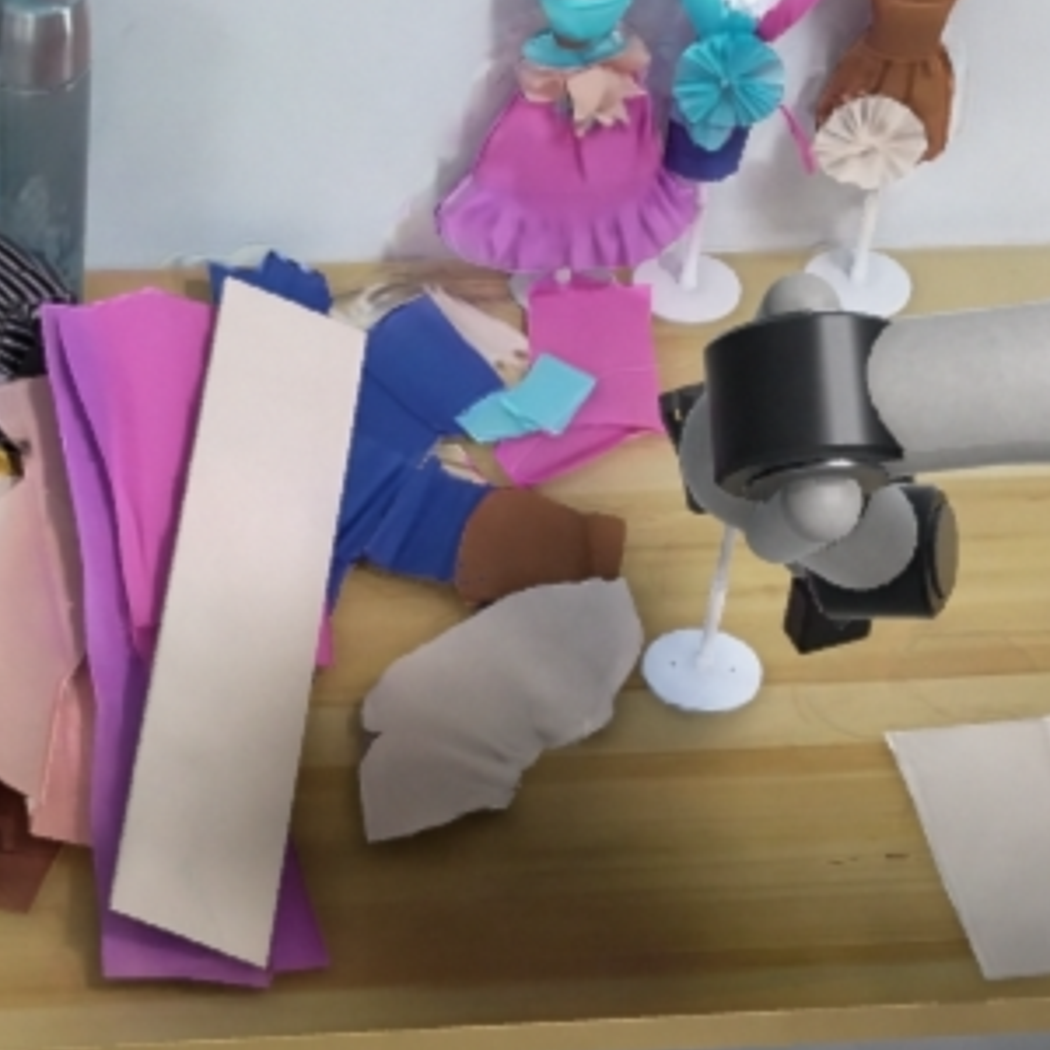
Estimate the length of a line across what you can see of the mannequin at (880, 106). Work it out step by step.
Real size ~ 7.6 cm
Endpoints: (822, 95), (951, 121)
Size in pixels = sqrt((951 - 822)**2 + (121 - 95)**2) = 132 px
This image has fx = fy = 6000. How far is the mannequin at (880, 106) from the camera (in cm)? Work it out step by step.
Depth = focal length * real size / size in pixels = 6000 * 7.6 / 132 = 345.5 cm
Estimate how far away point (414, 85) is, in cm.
336.5
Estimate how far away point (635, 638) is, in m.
3.184
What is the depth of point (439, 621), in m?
3.206
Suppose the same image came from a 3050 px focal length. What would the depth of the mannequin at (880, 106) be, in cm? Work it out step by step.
Depth = focal length * real size / size in pixels = 3050 * 7.6 / 132 = 175.6 cm
